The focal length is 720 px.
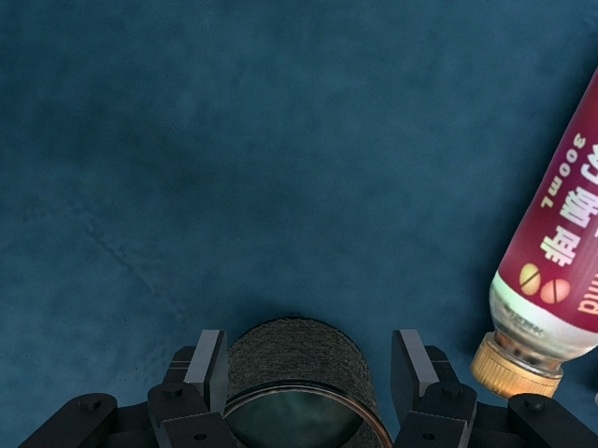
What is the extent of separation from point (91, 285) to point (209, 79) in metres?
0.122

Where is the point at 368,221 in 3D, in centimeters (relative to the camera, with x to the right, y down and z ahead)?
(3.5, -0.1, 36.2)

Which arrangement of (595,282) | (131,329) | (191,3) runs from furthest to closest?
1. (131,329)
2. (191,3)
3. (595,282)

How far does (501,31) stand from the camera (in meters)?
0.341

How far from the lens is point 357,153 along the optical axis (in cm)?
35.4

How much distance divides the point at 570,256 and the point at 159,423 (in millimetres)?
216

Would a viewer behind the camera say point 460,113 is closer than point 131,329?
Yes

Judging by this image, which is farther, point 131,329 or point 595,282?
point 131,329

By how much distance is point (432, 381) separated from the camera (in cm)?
17.9

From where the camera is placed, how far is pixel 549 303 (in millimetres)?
316

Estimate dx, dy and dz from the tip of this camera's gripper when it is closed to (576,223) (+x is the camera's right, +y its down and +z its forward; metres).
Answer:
(0.117, -0.042, 0.097)

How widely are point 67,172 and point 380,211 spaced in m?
0.157

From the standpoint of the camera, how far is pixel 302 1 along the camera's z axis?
1.109 feet

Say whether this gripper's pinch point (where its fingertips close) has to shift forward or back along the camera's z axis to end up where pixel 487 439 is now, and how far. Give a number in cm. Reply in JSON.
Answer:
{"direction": "back", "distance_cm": 4.8}

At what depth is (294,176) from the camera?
1.171 feet

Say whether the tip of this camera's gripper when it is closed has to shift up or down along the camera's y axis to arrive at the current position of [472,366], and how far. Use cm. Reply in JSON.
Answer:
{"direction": "down", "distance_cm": 2.8}

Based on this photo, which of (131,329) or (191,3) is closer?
(191,3)

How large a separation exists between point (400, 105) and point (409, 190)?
1.67 inches

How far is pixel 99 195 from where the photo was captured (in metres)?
0.359

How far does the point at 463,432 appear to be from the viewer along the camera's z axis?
14.7 cm

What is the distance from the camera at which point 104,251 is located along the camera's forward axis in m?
0.365

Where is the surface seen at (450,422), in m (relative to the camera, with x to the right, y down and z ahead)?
(0.031, 0.041, 0.148)

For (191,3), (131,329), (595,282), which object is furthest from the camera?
(131,329)

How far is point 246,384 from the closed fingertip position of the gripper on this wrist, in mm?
101

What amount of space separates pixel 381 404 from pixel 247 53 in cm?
19.6

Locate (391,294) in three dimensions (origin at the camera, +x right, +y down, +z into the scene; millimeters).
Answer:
(48, 36, 371)

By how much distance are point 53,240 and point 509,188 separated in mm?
231
